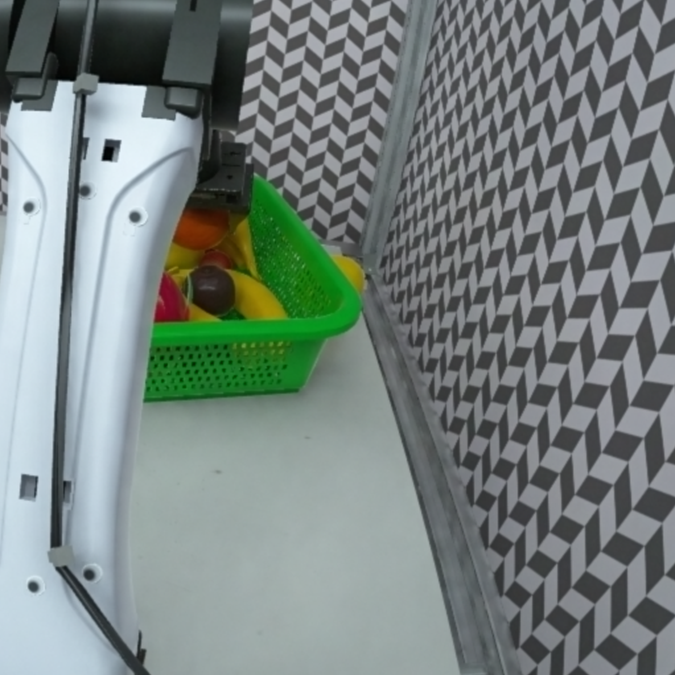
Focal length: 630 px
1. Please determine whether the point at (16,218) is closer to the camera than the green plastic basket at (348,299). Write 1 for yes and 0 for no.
1
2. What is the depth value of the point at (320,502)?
18.9 inches
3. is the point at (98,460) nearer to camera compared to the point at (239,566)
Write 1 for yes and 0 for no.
1
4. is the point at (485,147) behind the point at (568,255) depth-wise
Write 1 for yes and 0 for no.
1
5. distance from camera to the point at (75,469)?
6.5 inches
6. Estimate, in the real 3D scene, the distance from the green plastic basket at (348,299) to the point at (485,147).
8.8 inches
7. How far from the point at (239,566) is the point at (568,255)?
13.0 inches
